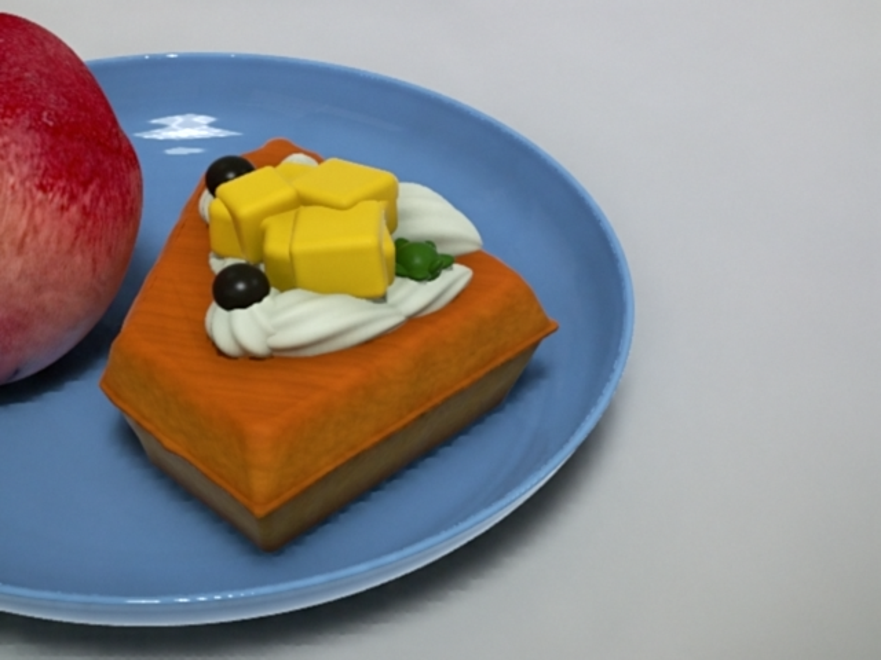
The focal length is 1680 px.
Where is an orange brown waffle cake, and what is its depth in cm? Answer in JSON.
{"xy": [325, 396], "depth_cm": 31.9}
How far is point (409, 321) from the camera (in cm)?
33.6
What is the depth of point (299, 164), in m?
0.352
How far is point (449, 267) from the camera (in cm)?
34.3
